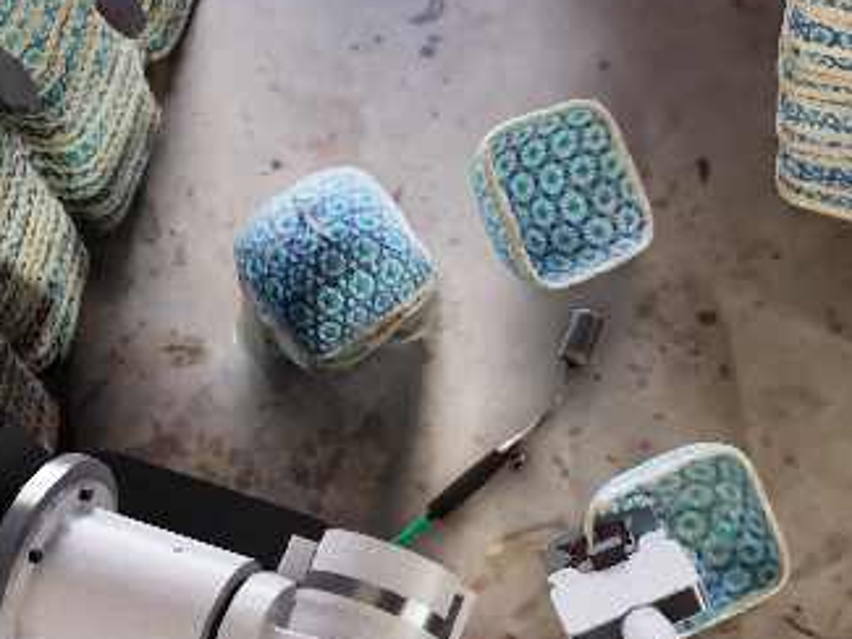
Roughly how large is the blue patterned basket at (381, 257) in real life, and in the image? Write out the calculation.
Real span ≈ 22.1 cm
Endpoints: (282, 194), (385, 337)
Span in pixels = √((385 − 282)² + (337 − 194)²) = 176 px
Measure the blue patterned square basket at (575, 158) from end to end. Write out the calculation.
Real span ≈ 22.4 cm
Endpoints: (527, 115), (592, 277)
Span in pixels = √((592 − 527)² + (277 − 115)²) = 175 px
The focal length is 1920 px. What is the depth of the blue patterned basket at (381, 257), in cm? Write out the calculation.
Depth = focal length × real span / span in pixels = 1920 × 22.1 / 176 = 241.1 cm
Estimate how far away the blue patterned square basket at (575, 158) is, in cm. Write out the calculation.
Depth = focal length × real span / span in pixels = 1920 × 22.4 / 175 = 245.8 cm
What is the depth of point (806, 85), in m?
2.367
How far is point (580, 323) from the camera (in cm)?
247.3
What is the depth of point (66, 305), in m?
2.486
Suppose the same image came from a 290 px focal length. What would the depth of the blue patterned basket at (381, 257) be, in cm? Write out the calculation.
Depth = focal length × real span / span in pixels = 290 × 22.1 / 176 = 36.4 cm
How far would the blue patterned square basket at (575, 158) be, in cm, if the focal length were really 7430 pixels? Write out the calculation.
Depth = focal length × real span / span in pixels = 7430 × 22.4 / 175 = 951.0 cm
